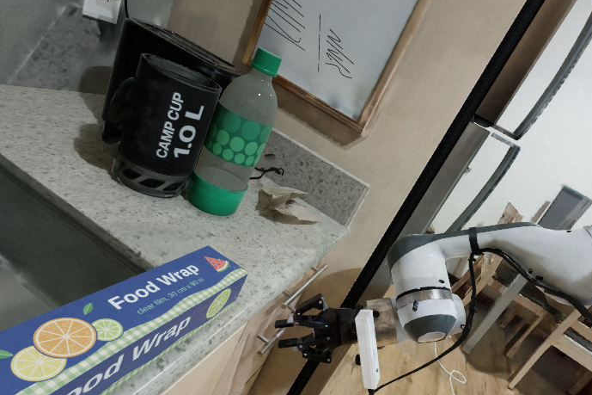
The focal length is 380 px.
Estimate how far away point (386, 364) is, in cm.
190.1
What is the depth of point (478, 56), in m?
0.67
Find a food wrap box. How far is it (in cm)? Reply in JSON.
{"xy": [37, 379], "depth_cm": 22.6}
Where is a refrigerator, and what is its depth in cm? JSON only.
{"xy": [532, 48], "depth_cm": 67.6}
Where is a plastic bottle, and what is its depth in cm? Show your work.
Location: (222, 161)
Edges: (205, 212), (262, 72)
Span in the image = √((262 − 205)² + (212 − 72)²) = 151 px
Physical span ≈ 22.4 cm
Distance from the camera = focal length × physical span / span in the image = 380 × 22.4 / 151 = 56.4 cm
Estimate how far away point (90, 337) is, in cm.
26.5
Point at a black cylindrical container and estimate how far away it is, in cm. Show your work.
Location: (167, 138)
Edges: (133, 190), (177, 63)
Span in the image = √((177 − 133)² + (190 − 63)²) = 134 px
Physical span ≈ 19.8 cm
Distance from the camera = focal length × physical span / span in the image = 380 × 19.8 / 134 = 56.1 cm
